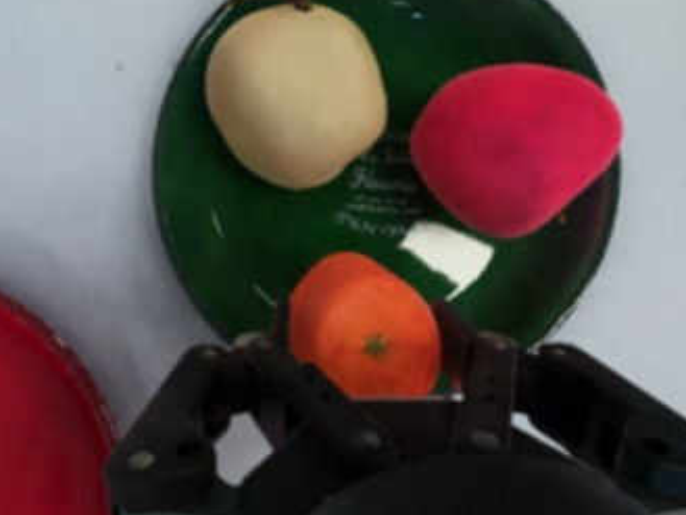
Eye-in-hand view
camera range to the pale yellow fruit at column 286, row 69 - 19.6cm
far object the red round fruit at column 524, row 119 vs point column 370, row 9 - point column 370, row 9
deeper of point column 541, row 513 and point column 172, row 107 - point column 172, row 107
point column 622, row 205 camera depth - 28.3cm
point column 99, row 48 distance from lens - 24.8cm
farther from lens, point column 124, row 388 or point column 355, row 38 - point column 124, row 388
